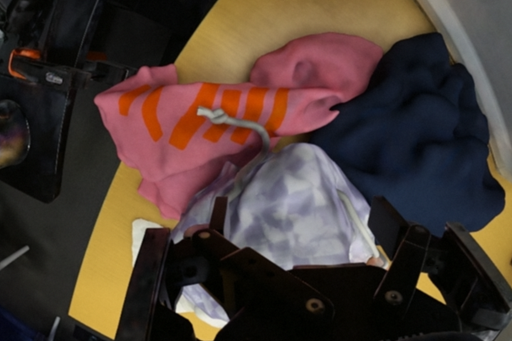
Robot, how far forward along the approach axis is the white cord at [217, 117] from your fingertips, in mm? 55 mm
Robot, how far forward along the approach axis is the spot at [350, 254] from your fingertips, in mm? 55 mm
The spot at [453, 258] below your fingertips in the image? yes
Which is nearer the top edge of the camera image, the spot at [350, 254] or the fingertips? the fingertips
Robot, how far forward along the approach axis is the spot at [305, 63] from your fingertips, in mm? 107 mm
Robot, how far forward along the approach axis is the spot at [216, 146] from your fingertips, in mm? 49 mm
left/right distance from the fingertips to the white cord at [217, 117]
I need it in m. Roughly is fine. left: 0.06 m
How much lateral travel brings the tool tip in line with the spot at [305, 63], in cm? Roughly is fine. right: 2 cm
